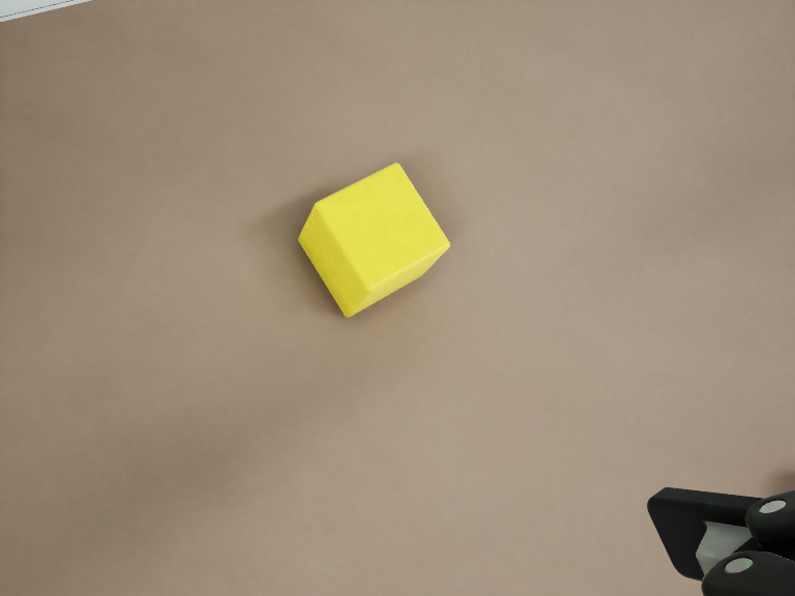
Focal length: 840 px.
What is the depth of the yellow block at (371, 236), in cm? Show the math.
Actual size ≈ 6.6 cm
Opposite edges: (317, 270), (425, 204)
Size in the image = √((425 - 317)² + (270 - 204)²) = 127 px
Distance from the camera = focal length × actual size / size in the image = 840 × 6.6 / 127 = 43.7 cm
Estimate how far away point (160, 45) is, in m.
0.450
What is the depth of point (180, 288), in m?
0.417
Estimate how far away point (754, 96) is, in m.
0.557
